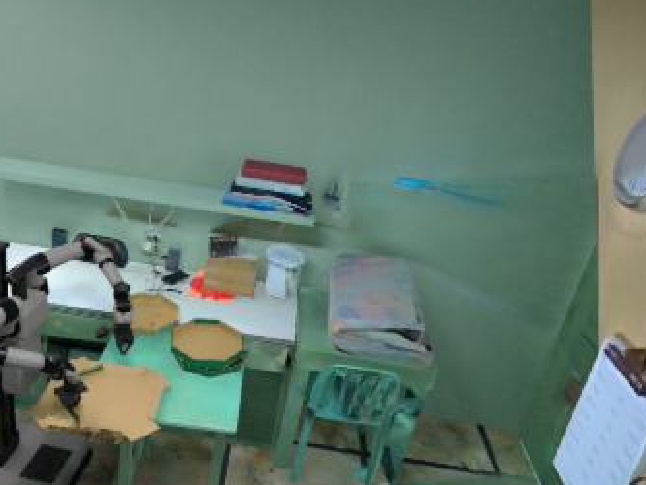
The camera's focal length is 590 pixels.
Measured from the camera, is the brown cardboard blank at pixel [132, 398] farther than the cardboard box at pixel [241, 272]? No
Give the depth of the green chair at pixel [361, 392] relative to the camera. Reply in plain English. Roughly 274 centimetres from the viewpoint.
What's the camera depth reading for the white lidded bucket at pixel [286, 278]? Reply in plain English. It's roughly 309 centimetres from the lens.
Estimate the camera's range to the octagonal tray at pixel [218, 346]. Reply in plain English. Roughly 259 centimetres.
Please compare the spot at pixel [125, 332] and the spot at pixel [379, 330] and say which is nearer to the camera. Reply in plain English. The nearer one is the spot at pixel [125, 332].
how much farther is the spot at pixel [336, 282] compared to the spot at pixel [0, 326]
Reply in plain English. About 90 centimetres further away.
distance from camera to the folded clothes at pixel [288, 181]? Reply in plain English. About 287 centimetres.
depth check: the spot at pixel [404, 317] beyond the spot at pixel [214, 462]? Yes
